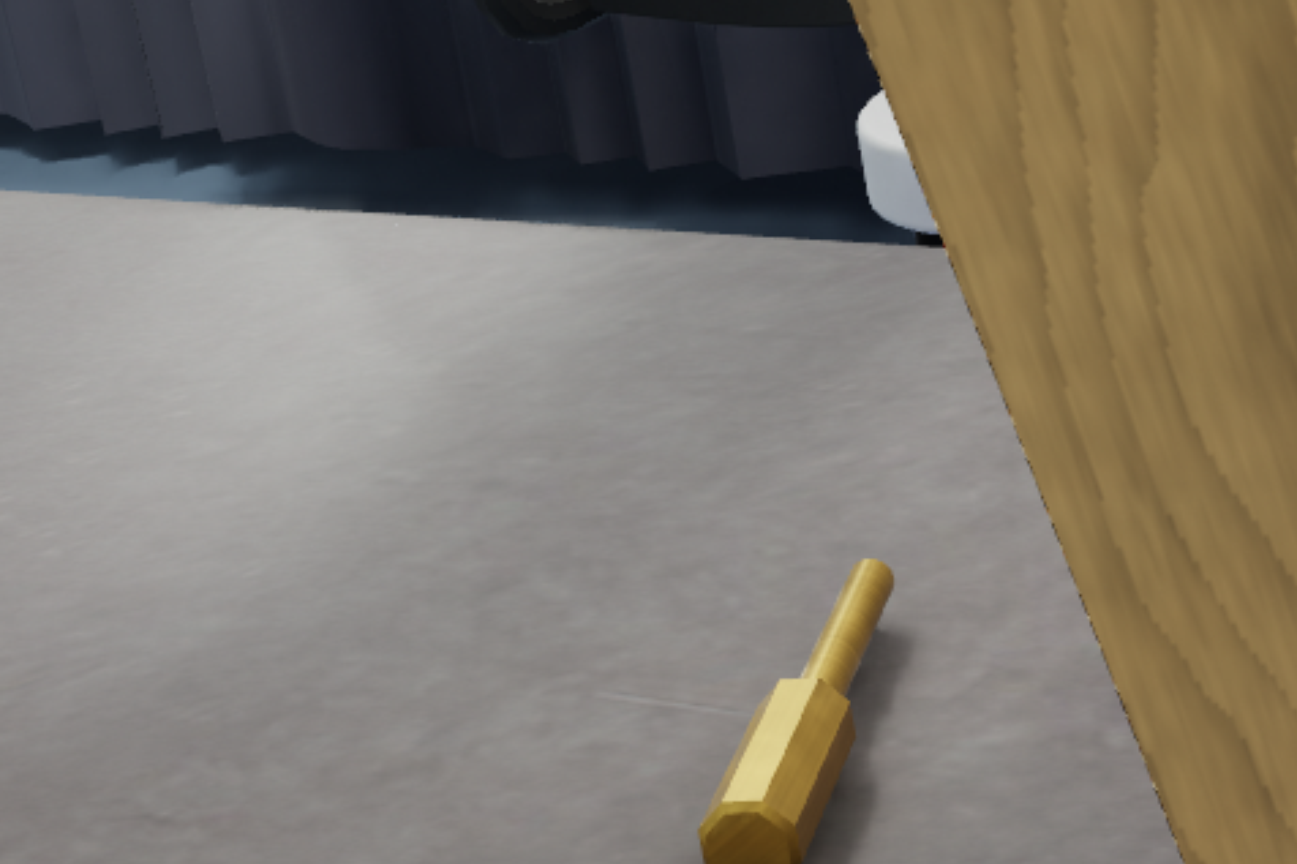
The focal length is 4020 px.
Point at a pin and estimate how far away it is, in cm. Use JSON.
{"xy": [756, 832], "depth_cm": 45.5}
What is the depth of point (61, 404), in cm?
65.4
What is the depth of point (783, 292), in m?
0.650
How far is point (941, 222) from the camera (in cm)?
21.4
